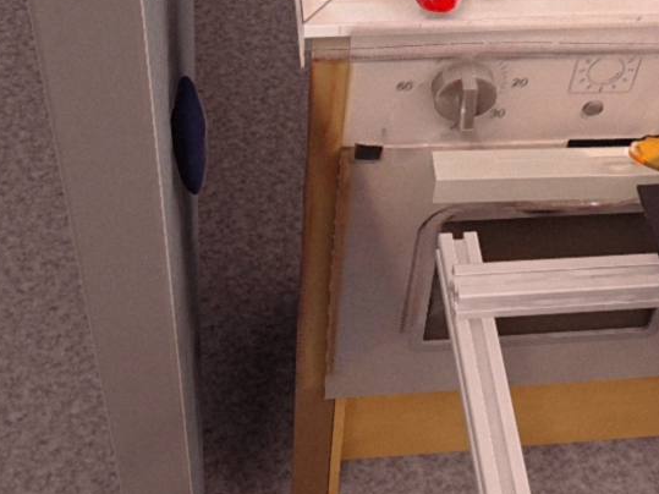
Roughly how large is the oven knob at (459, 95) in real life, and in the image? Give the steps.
Real span ≈ 4.1 cm
Edge pixels: (442, 116), (485, 67)
Span in pixels = √((485 - 442)² + (116 - 67)²) = 65 px
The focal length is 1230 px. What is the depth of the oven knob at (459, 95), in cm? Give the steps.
Distance from the camera = focal length × real span / span in pixels = 1230 × 4.1 / 65 = 77.6 cm
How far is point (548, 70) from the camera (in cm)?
77.2
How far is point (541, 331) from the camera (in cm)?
99.8
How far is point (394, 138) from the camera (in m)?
0.801
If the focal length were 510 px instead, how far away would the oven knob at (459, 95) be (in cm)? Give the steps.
Distance from the camera = focal length × real span / span in pixels = 510 × 4.1 / 65 = 32.2 cm
